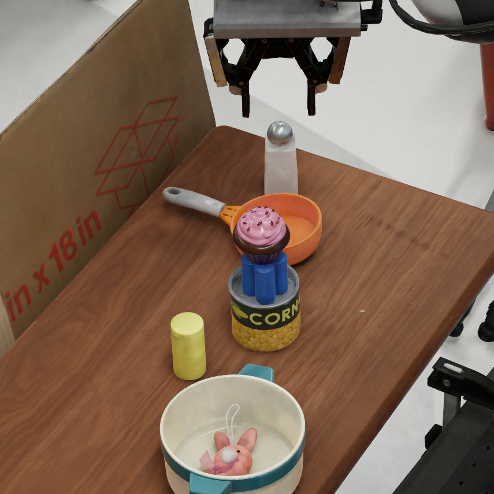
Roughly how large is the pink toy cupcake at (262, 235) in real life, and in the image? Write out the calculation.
Actual size ~ 5.0 cm
Edge pixels: (244, 213), (279, 255)
Size in pixels = sqrt((279 - 244)**2 + (255 - 213)**2) = 55 px
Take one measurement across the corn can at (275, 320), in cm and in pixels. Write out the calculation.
Actual size ~ 6.4 cm
Edge pixels: (231, 322), (300, 319)
Size in pixels = sqrt((300 - 231)**2 + (322 - 319)**2) = 69 px
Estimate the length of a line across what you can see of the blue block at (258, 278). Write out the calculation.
Actual size ~ 4.2 cm
Edge pixels: (241, 279), (287, 277)
Size in pixels = sqrt((287 - 241)**2 + (279 - 277)**2) = 46 px
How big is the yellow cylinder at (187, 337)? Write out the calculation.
Actual size ~ 6.5 cm
Edge pixels: (186, 312), (190, 380)
Size in pixels = sqrt((190 - 186)**2 + (380 - 312)**2) = 68 px
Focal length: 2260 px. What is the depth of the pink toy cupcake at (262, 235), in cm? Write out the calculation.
Distance = focal length * actual size / size in pixels = 2260 * 5.0 / 55 = 205.5 cm
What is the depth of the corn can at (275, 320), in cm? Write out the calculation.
Distance = focal length * actual size / size in pixels = 2260 * 6.4 / 69 = 209.6 cm
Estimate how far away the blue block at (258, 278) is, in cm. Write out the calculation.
Distance = focal length * actual size / size in pixels = 2260 * 4.2 / 46 = 206.3 cm
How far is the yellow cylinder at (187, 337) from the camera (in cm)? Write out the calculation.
Distance = focal length * actual size / size in pixels = 2260 * 6.5 / 68 = 216.0 cm
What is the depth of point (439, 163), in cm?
348.8
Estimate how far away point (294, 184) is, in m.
2.256
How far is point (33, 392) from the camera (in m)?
2.066
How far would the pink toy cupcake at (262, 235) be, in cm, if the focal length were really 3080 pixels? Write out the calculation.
Distance = focal length * actual size / size in pixels = 3080 * 5.0 / 55 = 280.0 cm
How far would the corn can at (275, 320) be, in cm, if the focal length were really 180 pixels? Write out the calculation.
Distance = focal length * actual size / size in pixels = 180 * 6.4 / 69 = 16.7 cm
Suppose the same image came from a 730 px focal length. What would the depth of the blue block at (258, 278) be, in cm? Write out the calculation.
Distance = focal length * actual size / size in pixels = 730 * 4.2 / 46 = 66.7 cm
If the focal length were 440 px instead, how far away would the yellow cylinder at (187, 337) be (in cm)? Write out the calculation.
Distance = focal length * actual size / size in pixels = 440 * 6.5 / 68 = 42.1 cm
